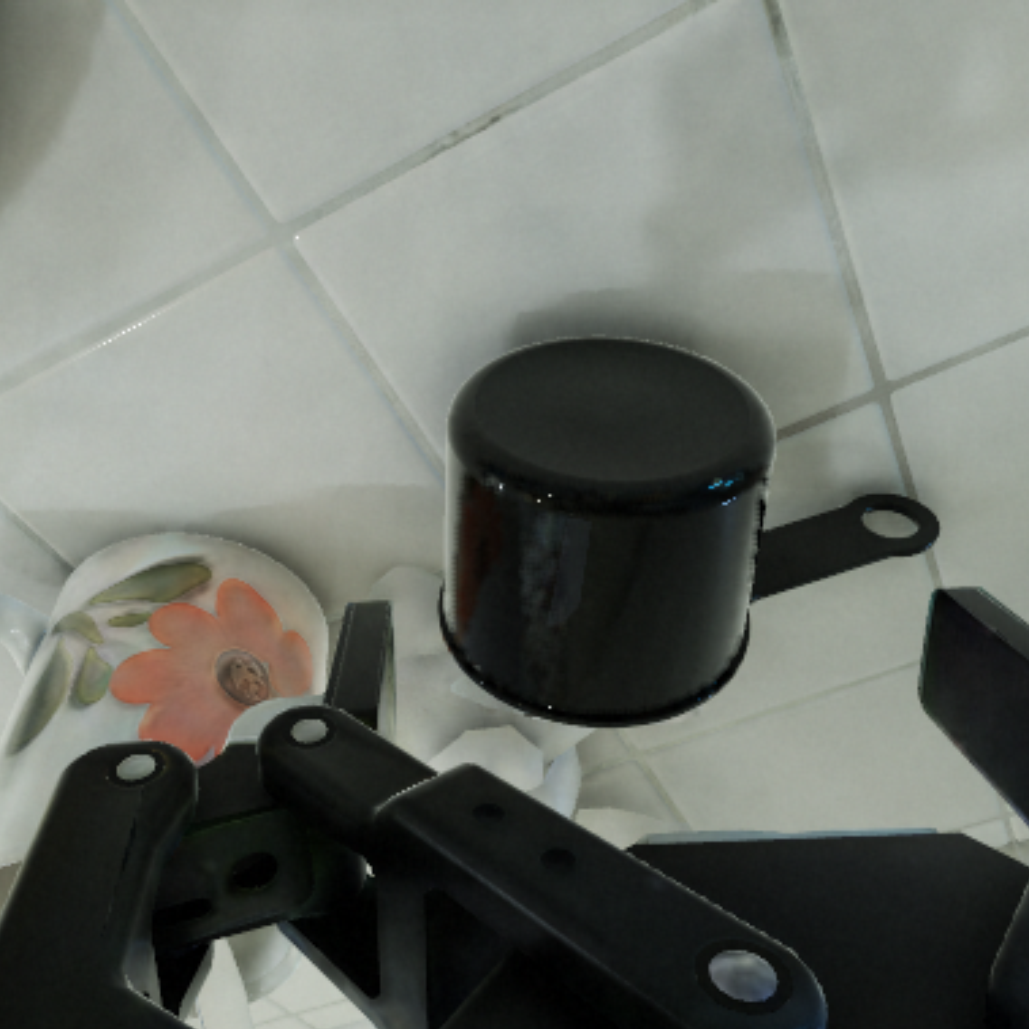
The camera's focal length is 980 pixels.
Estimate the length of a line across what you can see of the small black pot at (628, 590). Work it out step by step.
True size ≈ 9.1 cm
Edge pixels: (443, 638), (770, 412)
Size in the image = sqrt((770 - 443)^2 + (638 - 412)^2) = 397 px
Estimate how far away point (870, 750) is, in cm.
35.5
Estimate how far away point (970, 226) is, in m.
0.226
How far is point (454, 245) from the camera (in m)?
0.225
